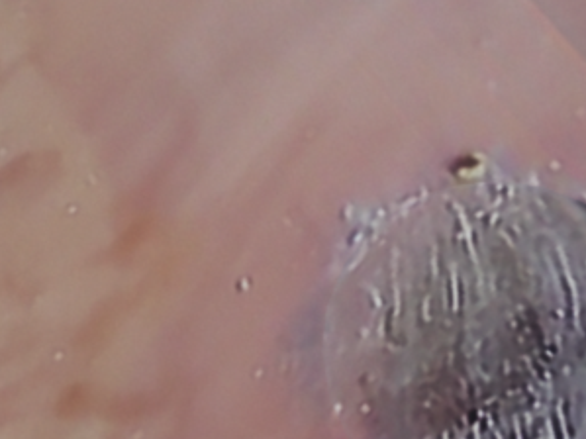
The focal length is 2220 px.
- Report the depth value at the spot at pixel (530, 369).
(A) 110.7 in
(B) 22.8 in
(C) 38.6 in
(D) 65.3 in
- (B) 22.8 in
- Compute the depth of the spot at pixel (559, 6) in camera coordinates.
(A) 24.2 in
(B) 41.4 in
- (A) 24.2 in
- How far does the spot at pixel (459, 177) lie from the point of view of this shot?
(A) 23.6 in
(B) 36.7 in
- (A) 23.6 in
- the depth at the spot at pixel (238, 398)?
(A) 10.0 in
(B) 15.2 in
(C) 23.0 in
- (C) 23.0 in
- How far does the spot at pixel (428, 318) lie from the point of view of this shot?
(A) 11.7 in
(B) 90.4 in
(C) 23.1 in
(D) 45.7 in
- (C) 23.1 in
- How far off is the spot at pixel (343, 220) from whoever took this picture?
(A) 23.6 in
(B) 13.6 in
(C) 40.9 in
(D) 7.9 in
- (A) 23.6 in
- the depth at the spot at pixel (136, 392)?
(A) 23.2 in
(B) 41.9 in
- (A) 23.2 in
